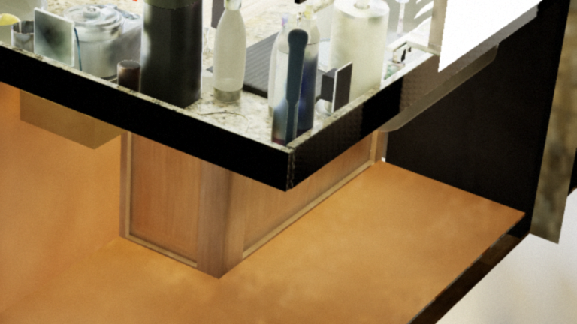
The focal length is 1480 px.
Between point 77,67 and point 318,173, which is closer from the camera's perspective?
point 77,67

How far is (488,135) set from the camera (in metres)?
5.037

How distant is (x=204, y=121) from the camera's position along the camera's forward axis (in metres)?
3.524

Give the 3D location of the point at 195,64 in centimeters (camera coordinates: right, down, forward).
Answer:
(-23.6, -24.8, 378.1)

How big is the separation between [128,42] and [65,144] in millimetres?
568

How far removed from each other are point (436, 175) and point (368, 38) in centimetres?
162.1

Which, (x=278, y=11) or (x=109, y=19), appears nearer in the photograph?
(x=109, y=19)

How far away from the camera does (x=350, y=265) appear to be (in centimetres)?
468.1

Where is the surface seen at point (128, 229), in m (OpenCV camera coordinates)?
(-0.508, 0.214, 4.721)

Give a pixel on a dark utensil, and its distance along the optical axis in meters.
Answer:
(296, 48), 3.360 meters

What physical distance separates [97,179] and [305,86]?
1147 millimetres

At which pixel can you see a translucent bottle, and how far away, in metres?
[231,91], 3.828 metres

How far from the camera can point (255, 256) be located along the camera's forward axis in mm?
4687

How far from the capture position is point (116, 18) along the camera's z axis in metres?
3.856

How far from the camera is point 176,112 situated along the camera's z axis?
3.560 meters

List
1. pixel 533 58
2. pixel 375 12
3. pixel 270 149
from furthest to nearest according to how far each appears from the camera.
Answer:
1. pixel 533 58
2. pixel 375 12
3. pixel 270 149

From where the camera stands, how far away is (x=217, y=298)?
446.6cm

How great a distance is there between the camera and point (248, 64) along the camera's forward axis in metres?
4.018

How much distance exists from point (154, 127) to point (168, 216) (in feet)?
3.355
